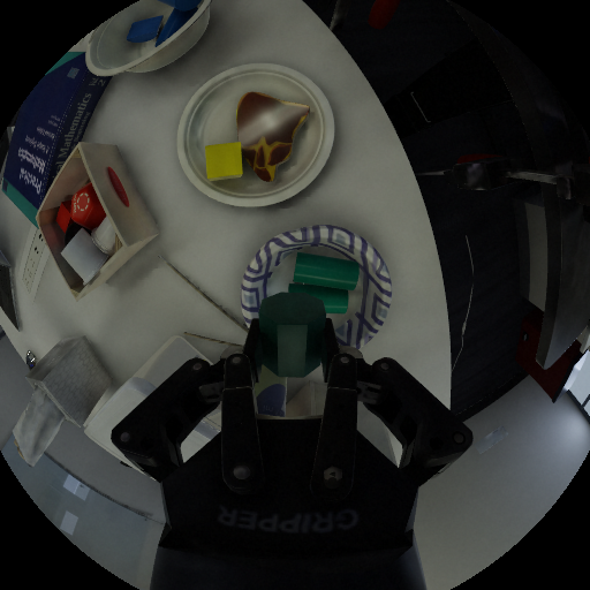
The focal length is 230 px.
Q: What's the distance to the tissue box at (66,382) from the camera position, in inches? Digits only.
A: 8.8
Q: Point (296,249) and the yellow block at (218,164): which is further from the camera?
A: point (296,249)
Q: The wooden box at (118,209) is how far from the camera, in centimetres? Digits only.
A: 16.2
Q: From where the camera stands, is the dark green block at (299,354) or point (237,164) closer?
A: dark green block at (299,354)
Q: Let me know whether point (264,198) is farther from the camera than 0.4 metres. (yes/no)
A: No.
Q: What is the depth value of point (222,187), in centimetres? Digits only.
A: 19.2
